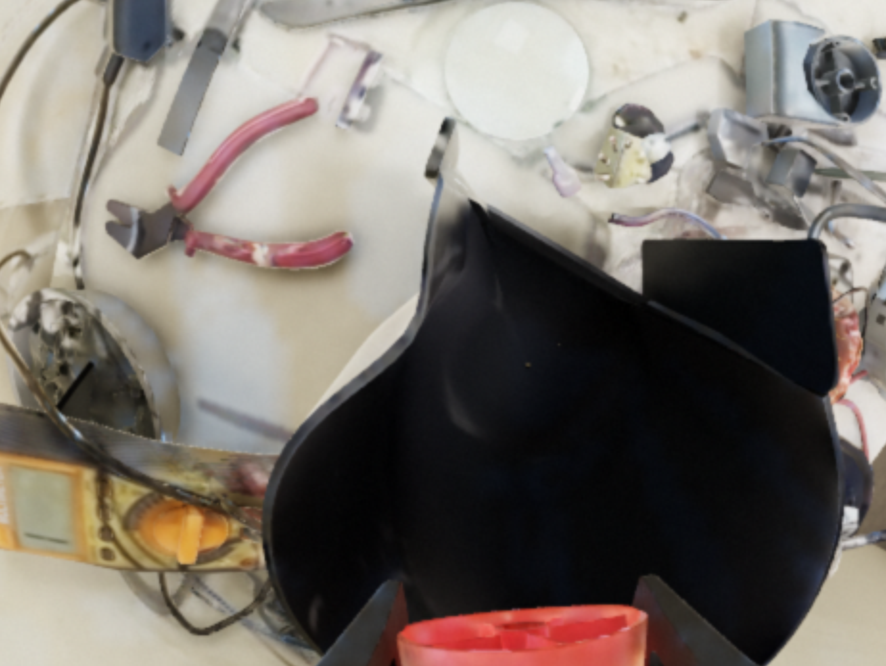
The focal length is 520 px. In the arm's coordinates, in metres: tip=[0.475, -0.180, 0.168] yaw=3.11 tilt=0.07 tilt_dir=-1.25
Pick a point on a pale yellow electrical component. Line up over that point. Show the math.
Pale yellow electrical component: pixel (628, 160)
Where the gripper would land: (511, 344)
Gap right in the image ≈ 0.044 m
Gap up in the image ≈ 0.081 m
Image right, in the arm's axes = (cos(yaw), sin(yaw)) = (cos(3.11), sin(3.11)) = (-1.000, 0.032)
Image up, in the arm's axes = (-sin(yaw), cos(yaw)) = (-0.032, -1.000)
Move = gap right * image right + gap up * image up = 0.044 * (-1.000, 0.032) + 0.081 * (-0.032, -1.000) = (-0.047, -0.080) m
Goal = tip + move = (0.475, -0.180) + (-0.047, -0.080) = (0.428, -0.260) m
Distance to move = sqrt((-0.047)^2 + (-0.080)^2) = 0.093 m
Lined up before moving (within 0.02 m)? 0.093 >= 0.02, so no
